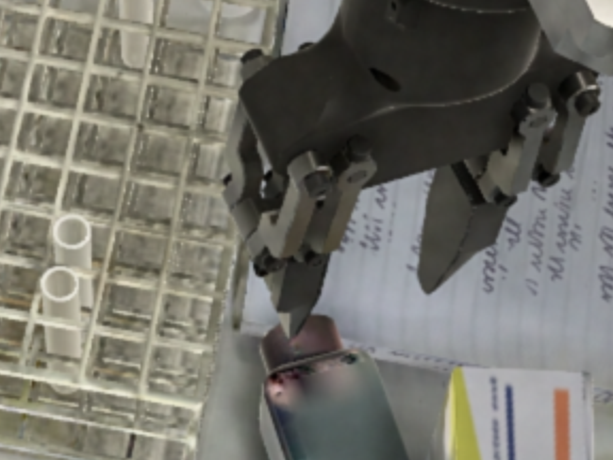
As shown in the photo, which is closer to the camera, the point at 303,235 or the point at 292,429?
the point at 303,235

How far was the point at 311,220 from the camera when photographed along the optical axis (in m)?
0.61

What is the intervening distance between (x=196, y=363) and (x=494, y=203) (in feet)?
0.58

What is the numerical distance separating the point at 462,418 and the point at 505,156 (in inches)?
3.88

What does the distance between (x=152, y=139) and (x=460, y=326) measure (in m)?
0.13

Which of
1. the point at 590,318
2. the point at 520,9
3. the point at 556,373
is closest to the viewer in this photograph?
the point at 520,9

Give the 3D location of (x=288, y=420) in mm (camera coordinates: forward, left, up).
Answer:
(749, 6, -61)

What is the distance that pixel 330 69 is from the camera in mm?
576

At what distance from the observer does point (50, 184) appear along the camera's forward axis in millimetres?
823

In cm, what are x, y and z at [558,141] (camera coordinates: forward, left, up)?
(62.2, -6.7, 2.3)

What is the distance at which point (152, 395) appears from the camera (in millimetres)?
715

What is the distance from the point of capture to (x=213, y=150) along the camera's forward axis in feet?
2.74

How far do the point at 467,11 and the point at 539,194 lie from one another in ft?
0.92

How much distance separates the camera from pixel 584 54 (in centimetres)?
46.9

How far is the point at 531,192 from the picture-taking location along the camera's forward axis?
81.2 cm

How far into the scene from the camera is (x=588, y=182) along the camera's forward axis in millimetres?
815

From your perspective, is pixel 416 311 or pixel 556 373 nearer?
pixel 556 373
